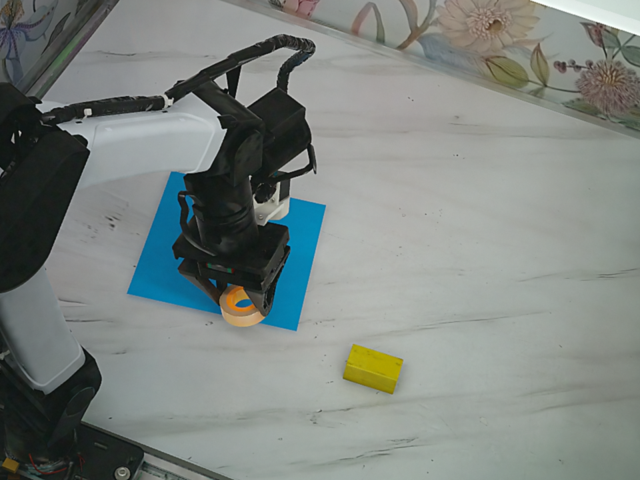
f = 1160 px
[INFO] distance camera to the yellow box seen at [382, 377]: 124 cm.
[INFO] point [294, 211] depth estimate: 141 cm.
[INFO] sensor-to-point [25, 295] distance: 91 cm.
